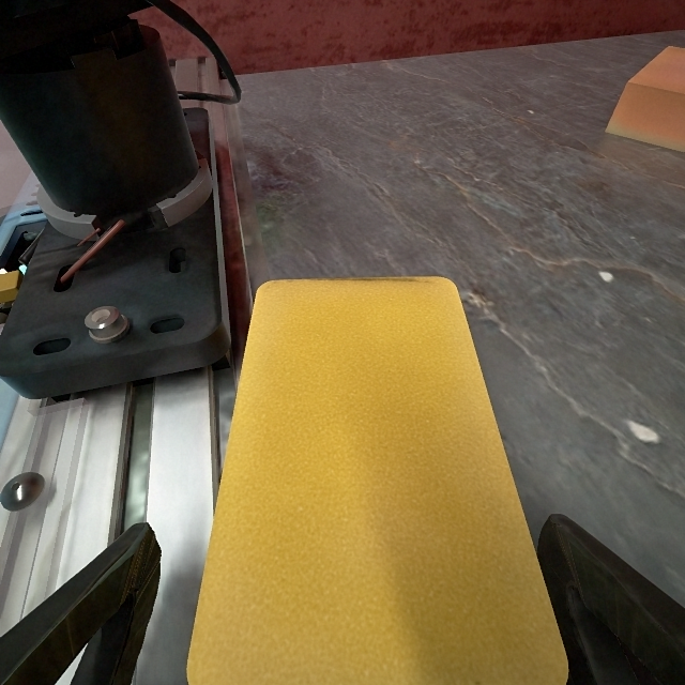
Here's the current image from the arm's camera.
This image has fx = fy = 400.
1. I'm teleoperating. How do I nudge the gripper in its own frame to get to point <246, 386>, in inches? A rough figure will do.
1 inch to the left, 1 inch up, 1 inch forward
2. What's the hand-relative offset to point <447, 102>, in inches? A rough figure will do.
3 inches to the right, 4 inches up, 12 inches forward
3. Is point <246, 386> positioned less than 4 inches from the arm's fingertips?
yep
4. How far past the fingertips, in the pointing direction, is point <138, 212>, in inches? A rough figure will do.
4 inches
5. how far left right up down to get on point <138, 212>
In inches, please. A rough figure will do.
3 inches to the left, 2 inches up
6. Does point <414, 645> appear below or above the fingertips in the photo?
below
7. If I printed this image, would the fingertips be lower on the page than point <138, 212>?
yep
